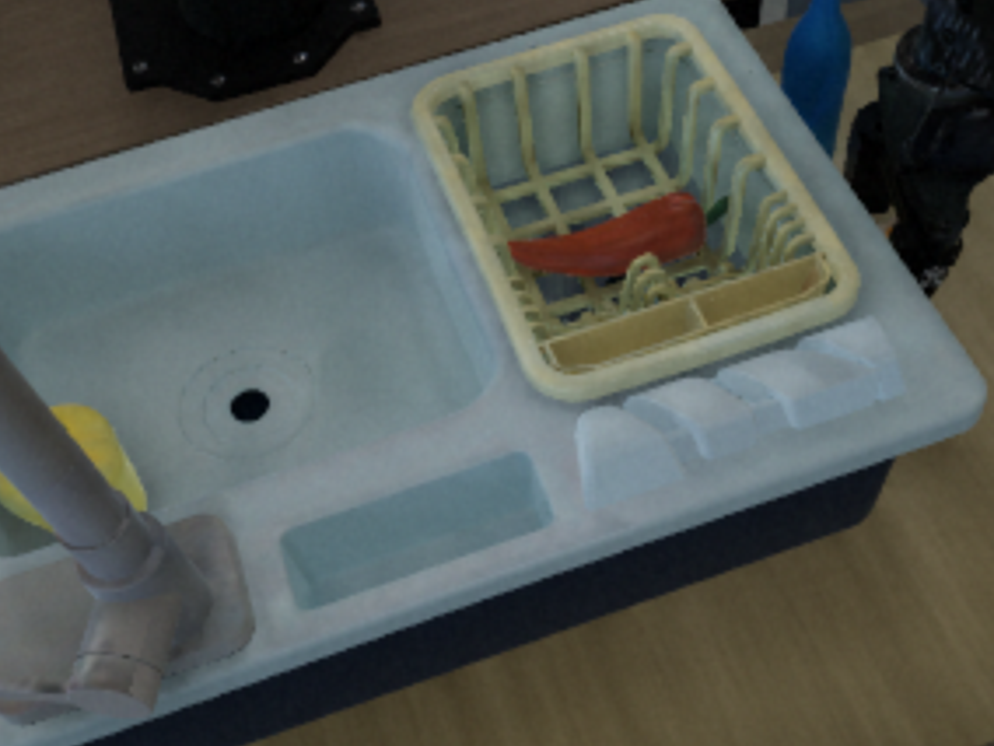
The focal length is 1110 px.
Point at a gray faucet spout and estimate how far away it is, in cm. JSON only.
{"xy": [148, 607], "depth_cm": 33.0}
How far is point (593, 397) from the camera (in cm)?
40.2
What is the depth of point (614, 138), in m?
0.535
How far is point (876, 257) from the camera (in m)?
0.428
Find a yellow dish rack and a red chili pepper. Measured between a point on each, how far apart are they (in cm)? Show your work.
Yellow dish rack: pixel (656, 351), depth ≈ 40.3 cm
Red chili pepper: pixel (614, 243), depth ≈ 47.0 cm
Gap across the image ≈ 5.8 cm
Depth gap = 47.0 - 40.3 = 6.7 cm
Distance = √(gap across the image² + depth gap²) = √(5.8² + 6.7²) = 8.9 cm
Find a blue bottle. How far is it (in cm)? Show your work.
Pixel: (824, 57)
Edge pixels: (784, 56), (850, 56)
Size in pixels = 850 - 784 = 66 px
True size ≈ 3.0 cm
Depth = focal length · true size / size in pixels = 1110 · 3.0 / 66 = 50.5 cm
